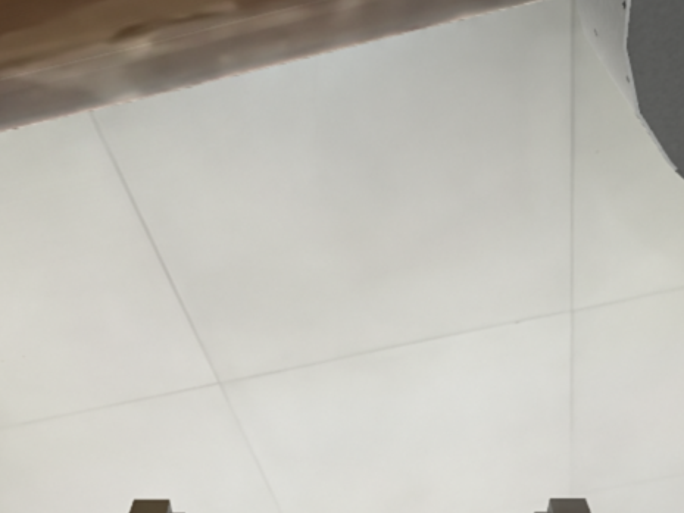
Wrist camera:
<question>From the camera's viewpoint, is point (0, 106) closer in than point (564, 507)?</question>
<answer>Nope</answer>
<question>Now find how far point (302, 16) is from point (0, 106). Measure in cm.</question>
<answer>5.3</answer>
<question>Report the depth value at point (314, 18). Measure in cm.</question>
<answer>13.2</answer>
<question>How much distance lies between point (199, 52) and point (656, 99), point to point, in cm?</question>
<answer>61.8</answer>
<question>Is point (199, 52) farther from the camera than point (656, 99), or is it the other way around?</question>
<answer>point (656, 99)</answer>
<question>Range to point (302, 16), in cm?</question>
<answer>13.2</answer>
